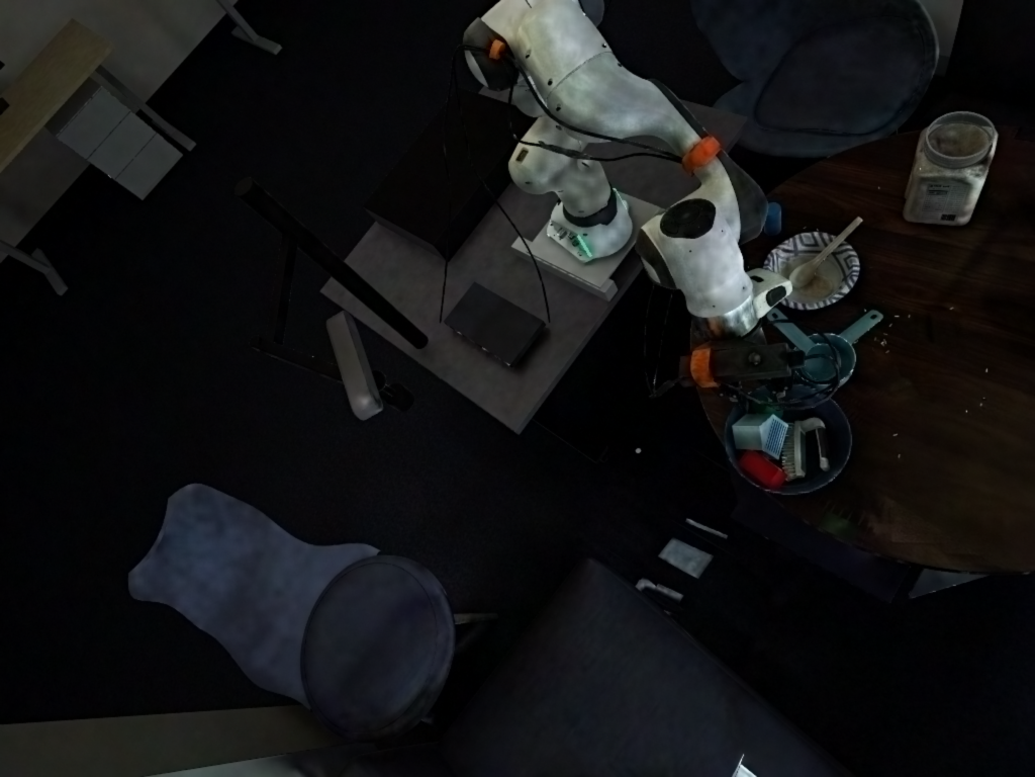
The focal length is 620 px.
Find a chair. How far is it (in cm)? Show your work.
Position in the image: (346, 640)
Edges: (159, 533), (443, 684)
Size in pixels = sqrt((443 - 159)^2 + (684 - 533)^2) = 322 px
Real size ≈ 94.8 cm
Depth = focal length * real size / size in pixels = 620 * 94.8 / 322 = 182.5 cm
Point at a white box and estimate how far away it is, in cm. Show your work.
Position in the image: (768, 430)
Edges: (731, 426), (784, 440)
Size in pixels = sqrt((784 - 731)^2 + (440 - 426)^2) = 55 px
Real size ≈ 8.1 cm
Depth = focal length * real size / size in pixels = 620 * 8.1 / 55 = 91.3 cm
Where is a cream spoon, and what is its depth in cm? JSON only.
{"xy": [795, 276], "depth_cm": 108.0}
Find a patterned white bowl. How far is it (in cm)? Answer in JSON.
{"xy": [837, 261], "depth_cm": 106.2}
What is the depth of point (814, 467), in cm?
95.7
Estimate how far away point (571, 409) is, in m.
2.37
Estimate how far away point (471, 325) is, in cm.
159.0
